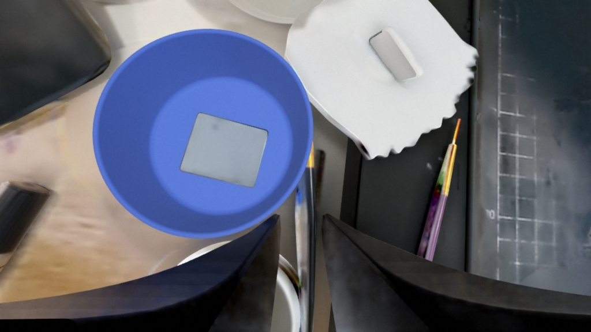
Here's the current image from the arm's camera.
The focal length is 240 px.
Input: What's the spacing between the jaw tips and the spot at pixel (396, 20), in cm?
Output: 10.4 centimetres
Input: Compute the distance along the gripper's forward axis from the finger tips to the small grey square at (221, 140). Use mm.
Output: 31 millimetres
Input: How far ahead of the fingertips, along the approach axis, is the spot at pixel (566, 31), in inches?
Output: 3.0 inches
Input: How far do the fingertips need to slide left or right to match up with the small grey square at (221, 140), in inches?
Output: left: 1.5 inches
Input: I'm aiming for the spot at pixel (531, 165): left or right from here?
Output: right
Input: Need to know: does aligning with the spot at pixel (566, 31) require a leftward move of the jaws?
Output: nope
